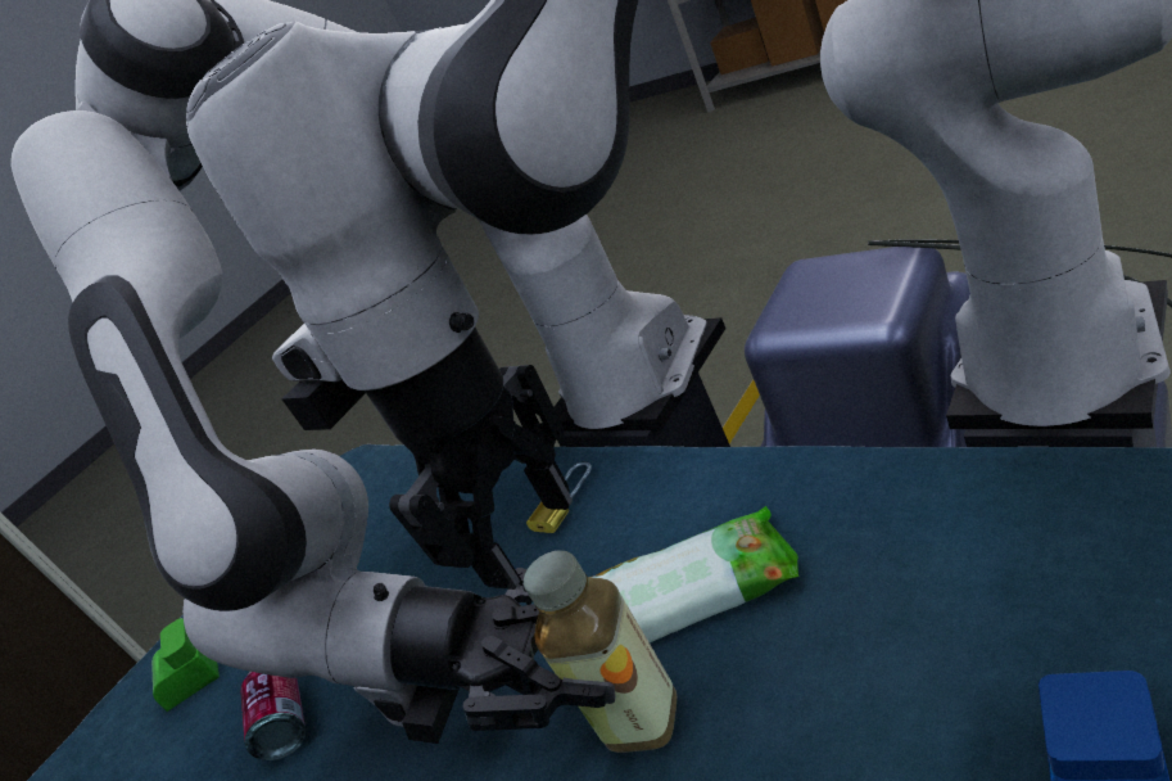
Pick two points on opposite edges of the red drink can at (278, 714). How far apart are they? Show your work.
Actual size: about 5.4 cm
Edge pixels: (242, 717), (302, 713)
Apparent size = sqrt((302 - 242)^2 + (717 - 713)^2) = 60 px
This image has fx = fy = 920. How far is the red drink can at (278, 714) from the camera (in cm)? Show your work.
Distance from the camera = focal length * actual size / apparent size = 920 * 5.4 / 60 = 82.8 cm
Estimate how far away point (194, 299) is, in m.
0.699
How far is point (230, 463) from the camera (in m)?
0.626
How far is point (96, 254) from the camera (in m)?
0.680
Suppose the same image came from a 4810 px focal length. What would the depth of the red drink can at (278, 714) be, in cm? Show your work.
Distance from the camera = focal length * actual size / apparent size = 4810 * 5.4 / 60 = 432.9 cm
